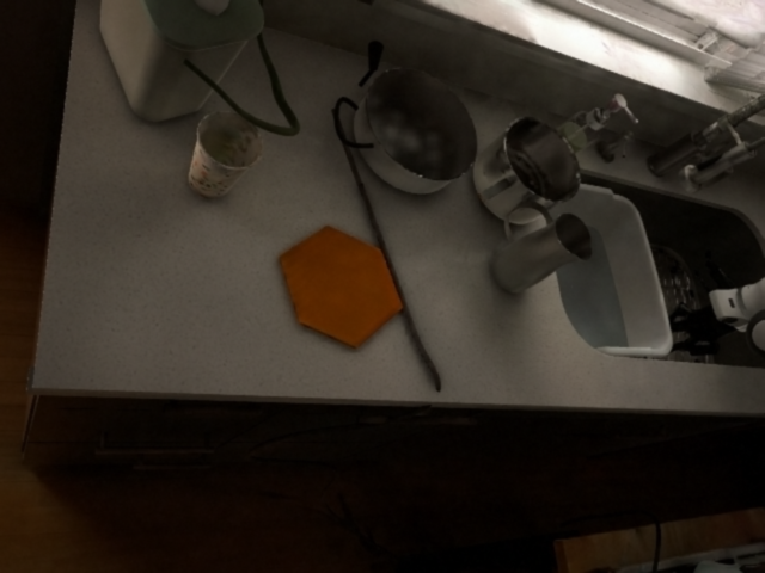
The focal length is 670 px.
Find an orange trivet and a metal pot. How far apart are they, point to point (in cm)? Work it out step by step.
Orange trivet: pixel (336, 297), depth ≈ 100.6 cm
Metal pot: pixel (505, 165), depth ≈ 115.0 cm
Difference in the image plane ≈ 35.6 cm
Depth difference = 115.0 - 100.6 = 14.4 cm
Total distance = √(difference in the image plane² + depth difference²) = √(35.6² + 14.4²) = 38.4 cm
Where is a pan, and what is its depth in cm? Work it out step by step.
Position in the image: (424, 141)
Edges: (368, 89), (461, 176)
Apparent size = √((461 - 368)² + (176 - 89)²) = 127 px
Real size ≈ 21.8 cm
Distance from the camera = focal length × real size / apparent size = 670 × 21.8 / 127 = 115.0 cm
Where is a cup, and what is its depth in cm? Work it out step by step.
Position in the image: (239, 141)
Edges: (197, 131), (241, 175)
Apparent size = √((241 - 197)² + (175 - 131)²) = 62 px
Real size ≈ 7.9 cm
Distance from the camera = focal length × real size / apparent size = 670 × 7.9 / 62 = 85.4 cm
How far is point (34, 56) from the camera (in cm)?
125.7
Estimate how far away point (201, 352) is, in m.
0.89
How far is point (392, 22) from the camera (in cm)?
114.8
